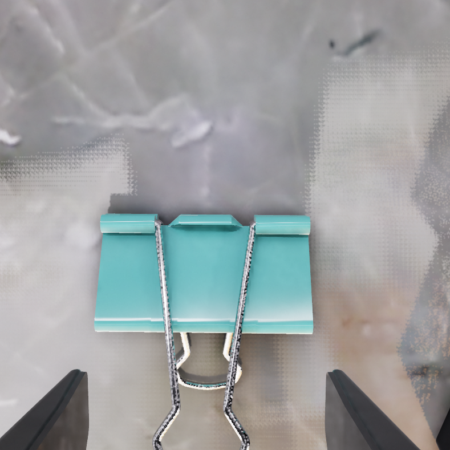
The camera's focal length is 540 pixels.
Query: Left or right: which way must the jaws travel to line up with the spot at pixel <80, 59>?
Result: Left, that's it.
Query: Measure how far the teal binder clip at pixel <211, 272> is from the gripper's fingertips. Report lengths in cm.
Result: I'd put it at 3.3 cm.
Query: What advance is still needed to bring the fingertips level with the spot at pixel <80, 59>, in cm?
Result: Looks like 2.7 cm.
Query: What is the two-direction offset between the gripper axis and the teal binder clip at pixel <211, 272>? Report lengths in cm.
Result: It's 0.1 cm right and 1.7 cm up.
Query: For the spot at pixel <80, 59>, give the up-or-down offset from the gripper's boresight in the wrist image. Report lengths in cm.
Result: Shift 6.5 cm up to line up.
